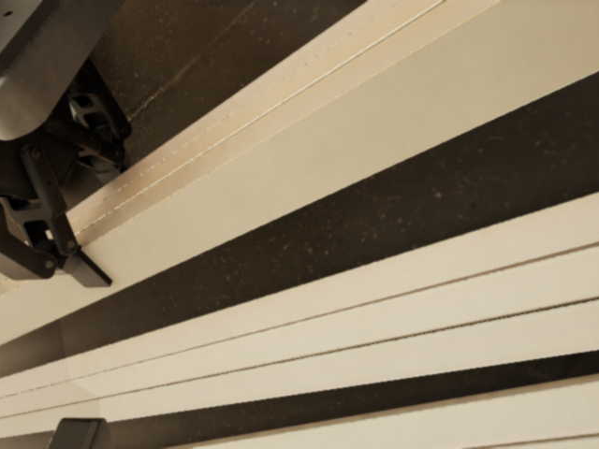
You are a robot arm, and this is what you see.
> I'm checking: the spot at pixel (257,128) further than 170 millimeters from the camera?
Yes
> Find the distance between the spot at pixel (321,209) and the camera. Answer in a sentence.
I'd estimate 415 millimeters.
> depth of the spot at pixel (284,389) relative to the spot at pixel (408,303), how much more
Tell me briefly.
By about 58 millimeters.
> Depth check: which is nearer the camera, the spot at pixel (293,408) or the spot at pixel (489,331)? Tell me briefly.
Should be the spot at pixel (489,331).
